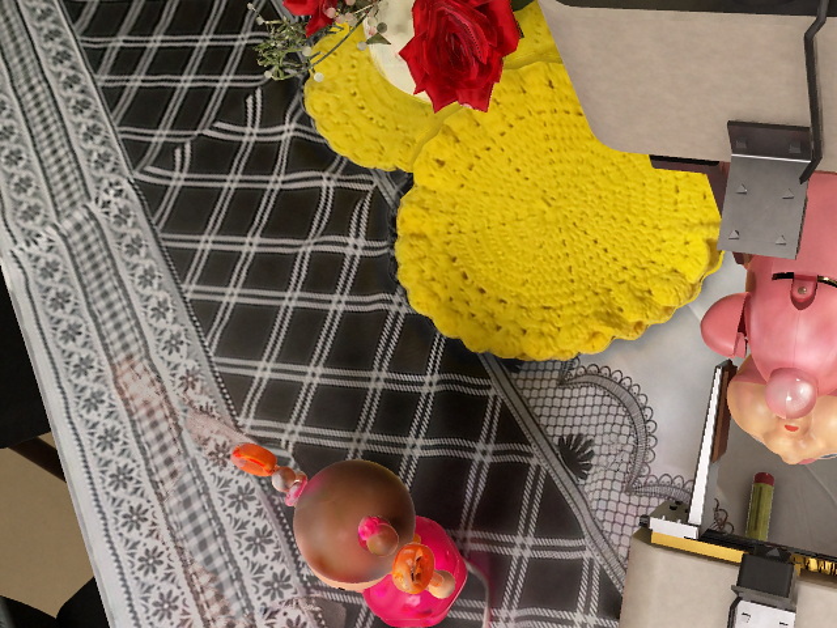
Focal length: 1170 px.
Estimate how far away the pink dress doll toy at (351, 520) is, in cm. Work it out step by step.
Physical size ≈ 7.7 cm
Edge pixels: (306, 562), (399, 478)
Size in the image = √((399 - 306)² + (562 - 478)²) = 125 px
Distance = focal length · physical size / size in the image = 1170 · 7.7 / 125 = 72.1 cm
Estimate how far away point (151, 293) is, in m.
1.058
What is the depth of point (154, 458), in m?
0.970
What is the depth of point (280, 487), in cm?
73.8
